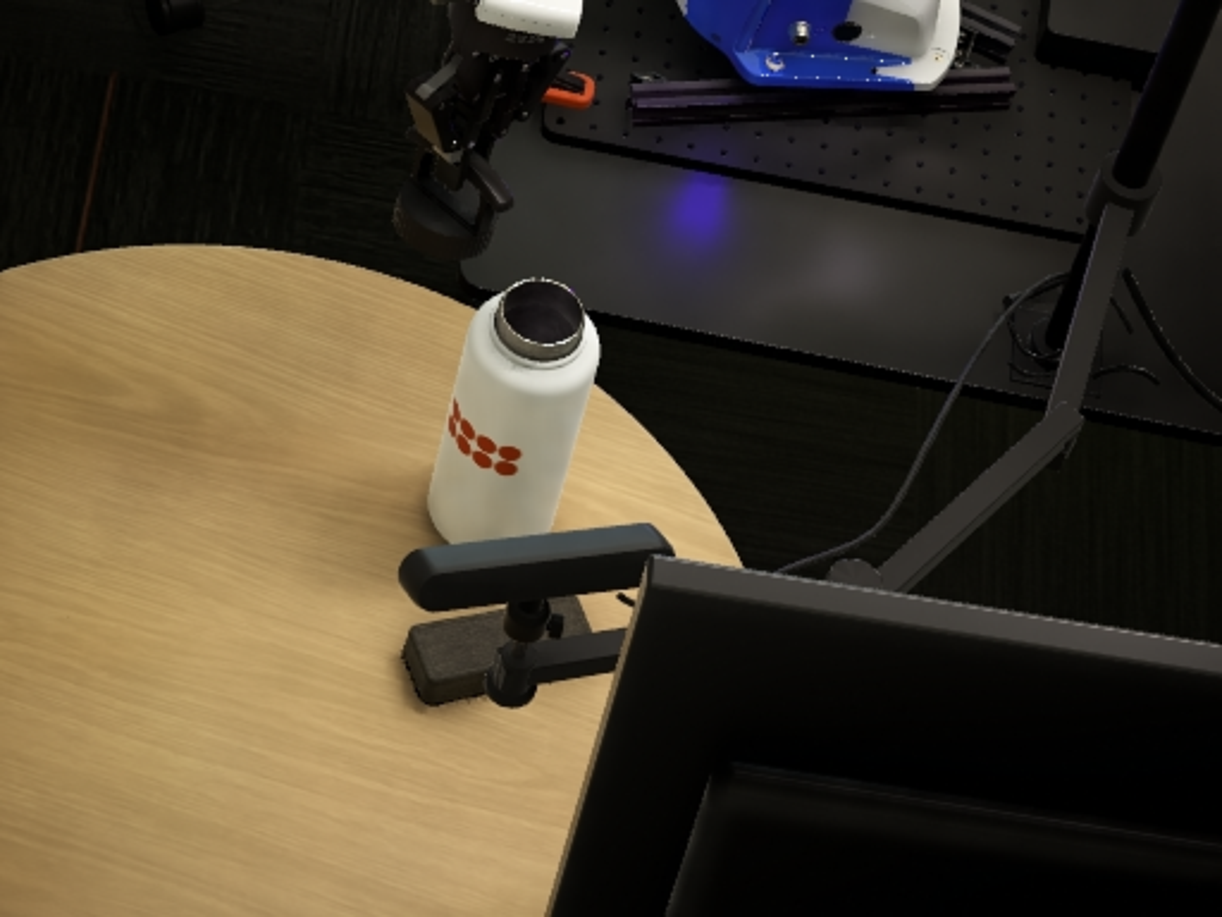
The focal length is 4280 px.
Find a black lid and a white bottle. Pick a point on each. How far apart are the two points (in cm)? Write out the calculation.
Black lid: at (430, 216), depth ≈ 285.3 cm
White bottle: at (528, 450), depth ≈ 291.6 cm
Offset in the image plane ≈ 16.8 cm
Depth offset = 291.6 - 285.3 = 6.3 cm
Total distance = sqrt(offset in the image plane^2 + depth offset^2) = sqrt(16.8^2 + 6.3^2) = 17.9 cm
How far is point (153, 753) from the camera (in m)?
2.881
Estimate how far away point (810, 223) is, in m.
3.248
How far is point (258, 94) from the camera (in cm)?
415.2
